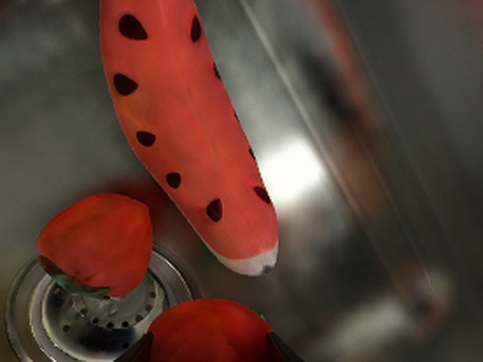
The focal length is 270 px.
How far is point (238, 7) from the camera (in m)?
0.14
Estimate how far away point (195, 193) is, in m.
0.11
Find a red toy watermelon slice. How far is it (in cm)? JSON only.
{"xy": [186, 86], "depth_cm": 10.5}
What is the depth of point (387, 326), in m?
0.17
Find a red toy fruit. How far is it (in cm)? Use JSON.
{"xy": [202, 357], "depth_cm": 8.6}
